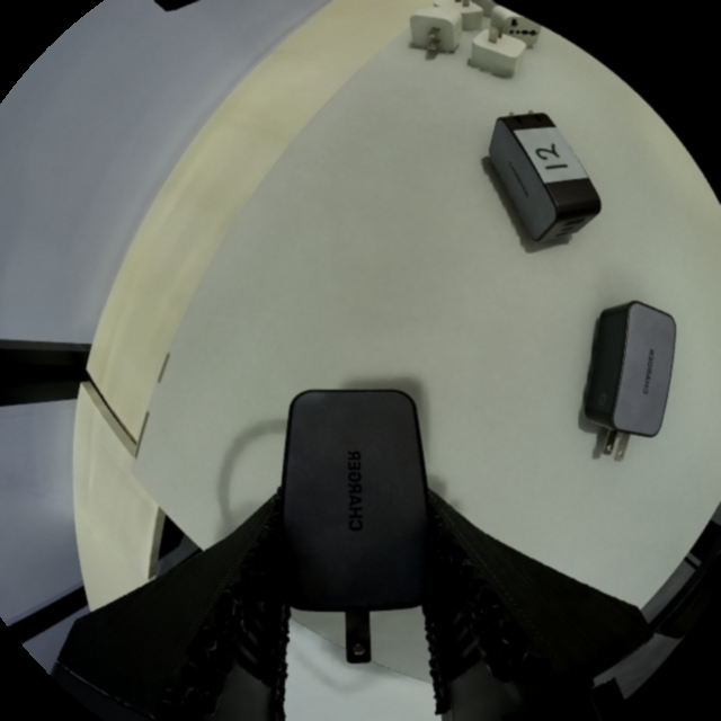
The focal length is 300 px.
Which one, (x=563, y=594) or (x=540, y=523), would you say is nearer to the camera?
(x=563, y=594)

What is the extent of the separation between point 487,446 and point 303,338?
4.66 inches

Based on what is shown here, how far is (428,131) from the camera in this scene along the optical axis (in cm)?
15.5

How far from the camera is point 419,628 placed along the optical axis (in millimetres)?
156

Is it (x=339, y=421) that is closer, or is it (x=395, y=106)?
(x=339, y=421)

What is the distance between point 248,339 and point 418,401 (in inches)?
4.22

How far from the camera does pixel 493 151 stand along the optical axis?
0.136 m

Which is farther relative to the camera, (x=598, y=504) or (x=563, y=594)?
(x=598, y=504)

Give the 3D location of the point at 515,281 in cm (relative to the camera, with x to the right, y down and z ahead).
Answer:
(8.4, -4.3, 14.7)

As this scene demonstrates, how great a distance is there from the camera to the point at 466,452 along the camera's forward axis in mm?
152

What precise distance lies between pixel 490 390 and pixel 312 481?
0.111 m

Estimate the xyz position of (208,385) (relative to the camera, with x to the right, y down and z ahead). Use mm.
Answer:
(-101, 17, 185)

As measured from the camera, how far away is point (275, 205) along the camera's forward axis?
0.175m

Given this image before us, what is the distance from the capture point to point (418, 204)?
0.157 meters

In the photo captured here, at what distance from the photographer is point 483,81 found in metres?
0.145

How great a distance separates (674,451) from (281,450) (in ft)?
0.871

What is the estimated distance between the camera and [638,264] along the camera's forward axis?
0.420ft
